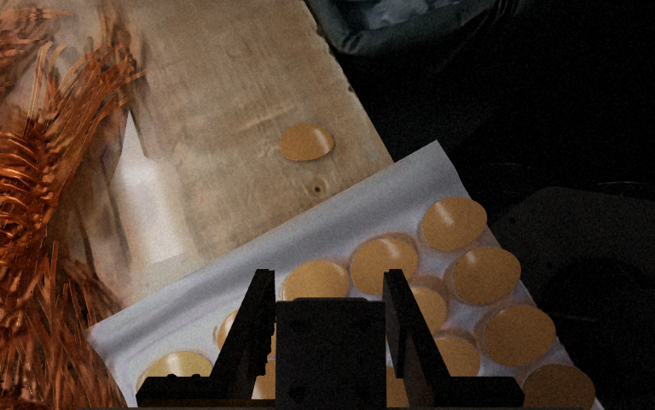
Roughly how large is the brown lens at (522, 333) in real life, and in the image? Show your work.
Real size ≈ 4.9 cm
Edge pixels: (485, 346), (553, 323)
Size in the image = √((553 - 485)² + (346 - 323)²) = 72 px
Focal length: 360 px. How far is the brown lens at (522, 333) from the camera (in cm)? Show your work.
Depth = focal length × real size / size in the image = 360 × 4.9 / 72 = 24.5 cm
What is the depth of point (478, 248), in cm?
26.0
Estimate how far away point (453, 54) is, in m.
0.411
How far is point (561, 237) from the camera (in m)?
0.736
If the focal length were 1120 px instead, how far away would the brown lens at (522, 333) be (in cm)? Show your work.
Depth = focal length × real size / size in the image = 1120 × 4.9 / 72 = 76.2 cm
